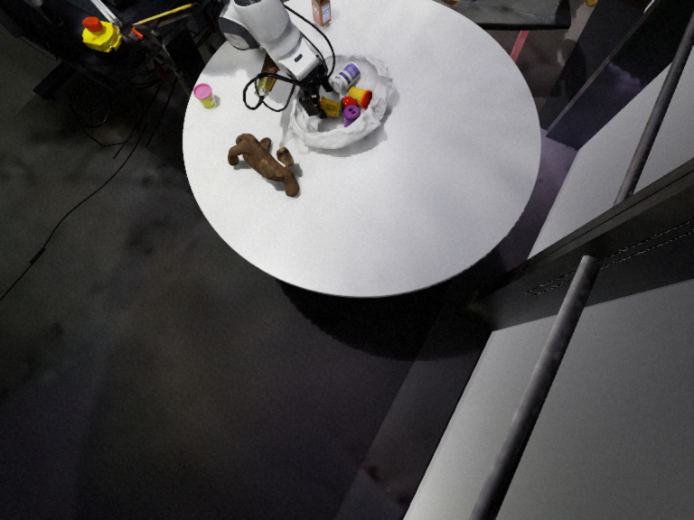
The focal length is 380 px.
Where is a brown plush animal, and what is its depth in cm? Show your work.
Location: (250, 150)
Edge pixels: (235, 144), (294, 175)
Apparent size = sqrt((294 - 235)^2 + (175 - 144)^2) = 67 px
True size ≈ 16.5 cm
Depth = focal length * true size / apparent size = 380 * 16.5 / 67 = 93.6 cm
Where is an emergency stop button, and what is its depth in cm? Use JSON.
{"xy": [94, 35], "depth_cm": 97.2}
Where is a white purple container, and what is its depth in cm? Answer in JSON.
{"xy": [348, 78], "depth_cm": 107.5}
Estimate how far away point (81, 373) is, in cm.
159.3
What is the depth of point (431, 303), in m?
1.68
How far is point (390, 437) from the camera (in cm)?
151.5
